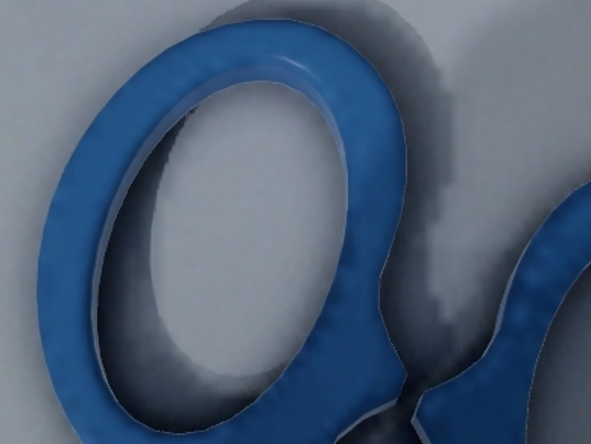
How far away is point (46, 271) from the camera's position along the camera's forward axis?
0.123m

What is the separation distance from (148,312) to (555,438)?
41 mm

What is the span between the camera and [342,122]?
12.8 cm

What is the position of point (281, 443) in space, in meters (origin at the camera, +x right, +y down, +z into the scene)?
(-0.001, 0.020, 0.119)

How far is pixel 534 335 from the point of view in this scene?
122mm

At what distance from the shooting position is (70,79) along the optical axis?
0.449 feet

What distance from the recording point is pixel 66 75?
137 mm

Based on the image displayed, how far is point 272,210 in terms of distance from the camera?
13.3 centimetres

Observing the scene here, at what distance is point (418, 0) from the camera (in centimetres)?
14.0

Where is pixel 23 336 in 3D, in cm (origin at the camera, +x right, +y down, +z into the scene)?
(-2.6, 1.1, 12.9)

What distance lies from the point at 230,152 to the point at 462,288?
0.087ft

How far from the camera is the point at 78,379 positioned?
0.120 metres

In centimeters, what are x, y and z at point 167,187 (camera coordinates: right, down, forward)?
(-1.3, -0.3, 13.4)

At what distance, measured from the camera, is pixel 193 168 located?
134mm
